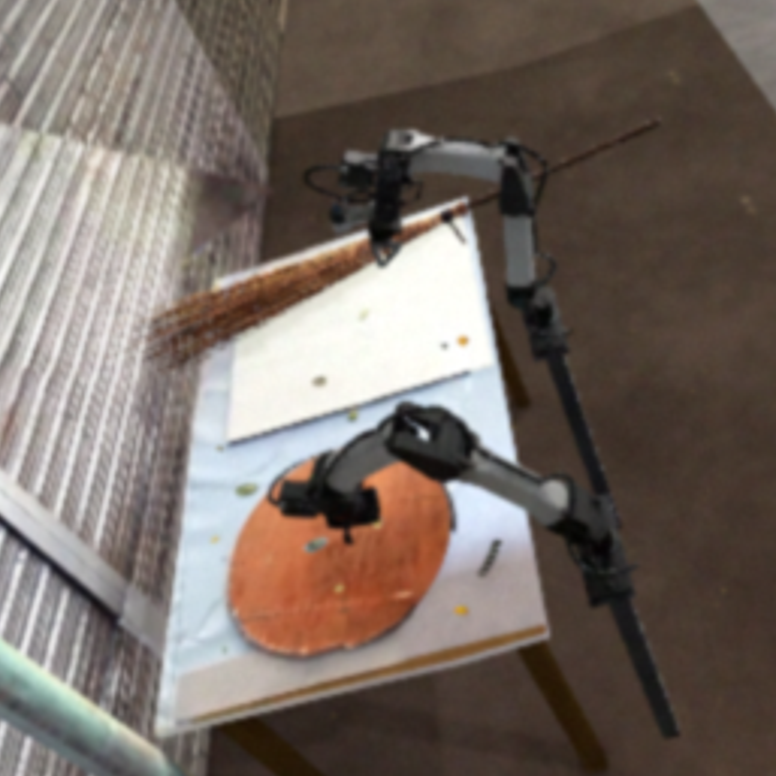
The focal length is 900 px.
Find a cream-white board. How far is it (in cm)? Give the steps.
Position in the image: (381, 357)
Opposite edges: (232, 365), (477, 291)
Apparent size = √((477 - 232)² + (365 - 291)²) = 256 px
Real size ≈ 65.3 cm
Depth = focal length · real size / apparent size = 900 · 65.3 / 256 = 229.6 cm
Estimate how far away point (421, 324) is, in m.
2.183
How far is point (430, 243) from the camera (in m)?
2.398
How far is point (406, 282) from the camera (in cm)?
231.5
